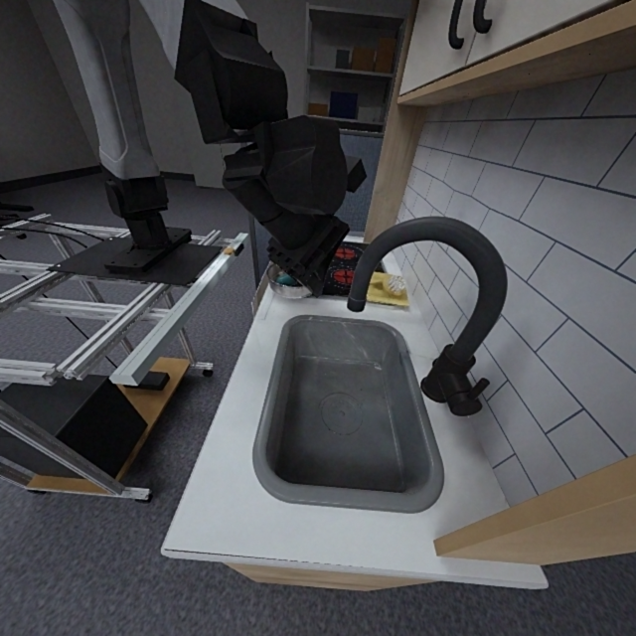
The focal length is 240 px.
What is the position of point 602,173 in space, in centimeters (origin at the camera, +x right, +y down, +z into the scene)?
(19.1, -9.7, 15.7)

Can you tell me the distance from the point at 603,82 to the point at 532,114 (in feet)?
0.204

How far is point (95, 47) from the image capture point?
0.272 meters

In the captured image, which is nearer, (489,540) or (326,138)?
(489,540)

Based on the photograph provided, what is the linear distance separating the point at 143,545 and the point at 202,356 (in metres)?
0.647

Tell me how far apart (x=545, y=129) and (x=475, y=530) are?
1.028 feet

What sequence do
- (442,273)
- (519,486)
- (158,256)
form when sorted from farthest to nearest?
(158,256) → (442,273) → (519,486)

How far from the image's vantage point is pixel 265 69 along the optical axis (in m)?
0.197

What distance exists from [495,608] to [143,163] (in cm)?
121.4

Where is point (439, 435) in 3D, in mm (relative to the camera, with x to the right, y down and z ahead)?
(128, 124, 247)

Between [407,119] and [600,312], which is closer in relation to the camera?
[600,312]

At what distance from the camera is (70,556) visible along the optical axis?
0.589m

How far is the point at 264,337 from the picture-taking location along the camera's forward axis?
13.31 inches

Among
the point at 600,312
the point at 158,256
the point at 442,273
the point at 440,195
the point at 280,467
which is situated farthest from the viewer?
the point at 158,256

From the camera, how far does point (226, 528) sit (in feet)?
0.588

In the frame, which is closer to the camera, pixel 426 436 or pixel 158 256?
pixel 426 436

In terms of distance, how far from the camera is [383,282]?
0.430 meters

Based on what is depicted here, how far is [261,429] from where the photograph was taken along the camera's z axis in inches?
9.16

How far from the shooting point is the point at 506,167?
0.800 ft

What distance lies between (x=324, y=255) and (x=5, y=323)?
70.22 inches

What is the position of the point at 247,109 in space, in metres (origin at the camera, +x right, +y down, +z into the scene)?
(-0.060, -0.177, 0.200)

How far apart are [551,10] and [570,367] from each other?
0.219m

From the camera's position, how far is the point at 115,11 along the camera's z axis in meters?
0.265
